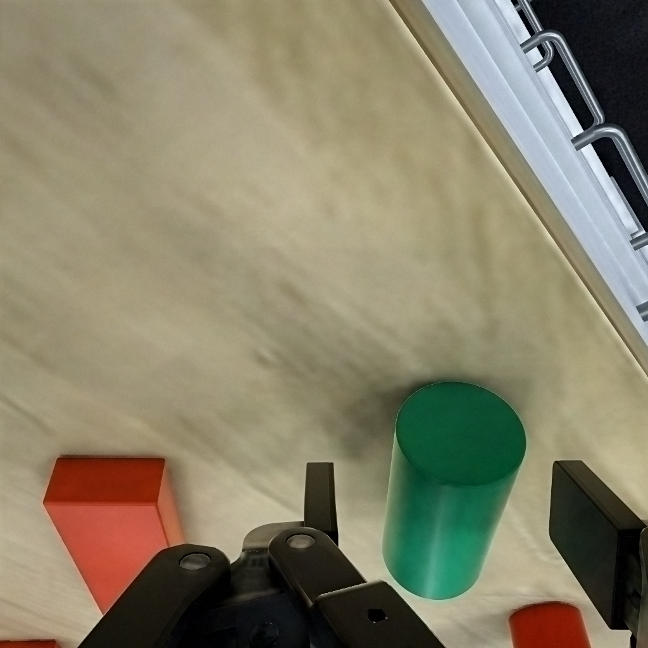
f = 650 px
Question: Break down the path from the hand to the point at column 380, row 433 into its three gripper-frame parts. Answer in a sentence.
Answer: The displacement from the fingertips to the point at column 380, row 433 in the end-effector frame is 0.015 m to the left, 0.013 m up and 0.008 m forward.

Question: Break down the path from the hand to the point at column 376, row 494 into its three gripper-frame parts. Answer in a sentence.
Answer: The displacement from the fingertips to the point at column 376, row 494 in the end-effector frame is 0.014 m to the left, 0.013 m down and 0.026 m forward.

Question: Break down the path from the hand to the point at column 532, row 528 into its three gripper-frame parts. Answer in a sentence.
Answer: The displacement from the fingertips to the point at column 532, row 528 in the end-effector frame is 0.039 m to the right, 0.032 m down and 0.039 m forward.

